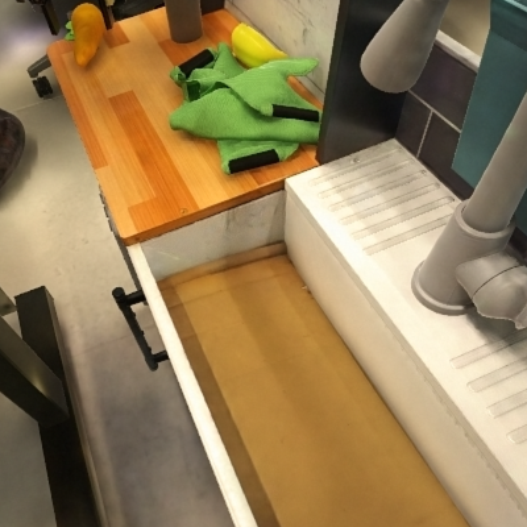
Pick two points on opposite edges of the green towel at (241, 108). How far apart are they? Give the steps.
True span: about 14.0 cm
Endpoints: (176, 108), (318, 108)
Span in pixels = 318 - 176 = 142 px
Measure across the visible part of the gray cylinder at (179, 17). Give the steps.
True span: about 4.2 cm
Endpoints: (167, 19), (201, 15)
Span in pixels = sqrt((201 - 167)^2 + (19 - 15)^2) = 34 px
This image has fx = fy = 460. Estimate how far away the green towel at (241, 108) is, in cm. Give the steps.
Distance from the camera = focal length * true span / span in pixels = 460 * 14.0 / 142 = 45.4 cm
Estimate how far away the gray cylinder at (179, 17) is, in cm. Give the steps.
Distance from the camera = focal length * true span / span in pixels = 460 * 4.2 / 34 = 56.8 cm
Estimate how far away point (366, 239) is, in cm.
37.4
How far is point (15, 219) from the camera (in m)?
1.289
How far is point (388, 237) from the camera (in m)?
0.372
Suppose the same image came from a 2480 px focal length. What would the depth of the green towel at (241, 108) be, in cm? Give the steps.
Distance from the camera = focal length * true span / span in pixels = 2480 * 14.0 / 142 = 244.5 cm
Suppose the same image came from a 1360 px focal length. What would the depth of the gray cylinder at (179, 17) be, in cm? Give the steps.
Distance from the camera = focal length * true span / span in pixels = 1360 * 4.2 / 34 = 168.0 cm
